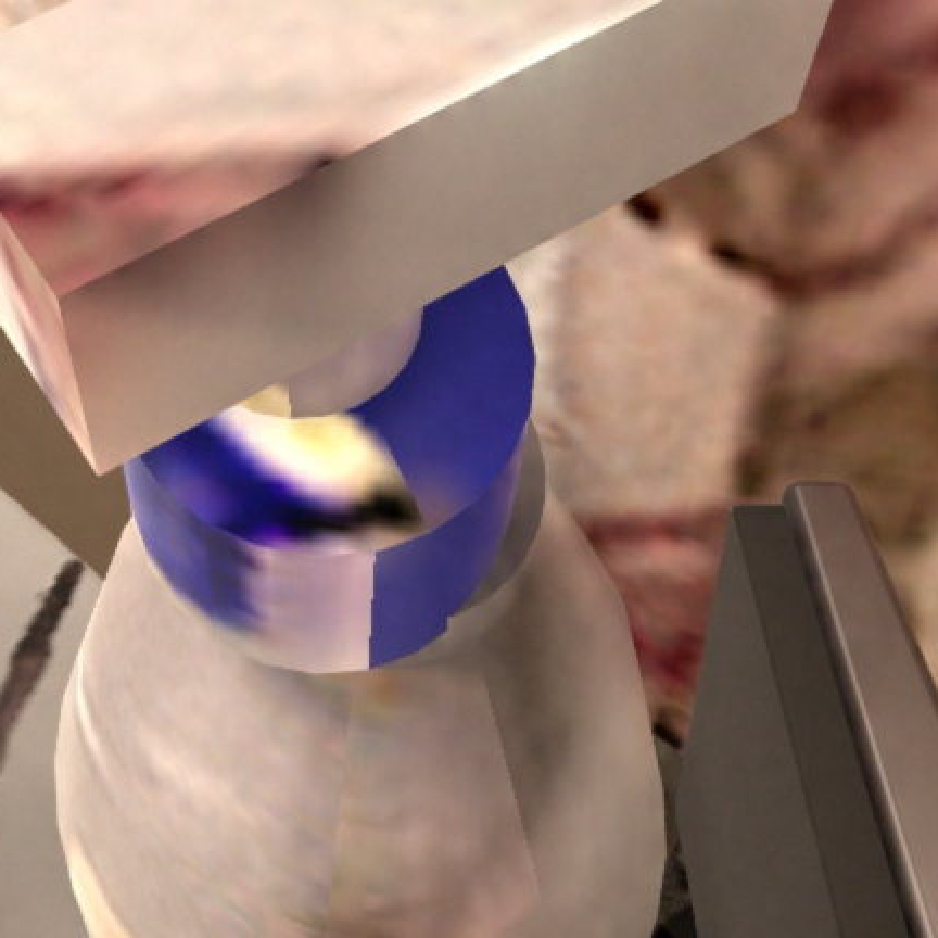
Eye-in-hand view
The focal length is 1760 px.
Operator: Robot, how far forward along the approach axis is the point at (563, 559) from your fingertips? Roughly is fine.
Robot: I'd say 3 cm.
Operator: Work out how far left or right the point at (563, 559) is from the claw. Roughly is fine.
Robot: Probably 2 cm to the right.
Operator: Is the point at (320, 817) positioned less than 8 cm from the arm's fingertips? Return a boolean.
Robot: true
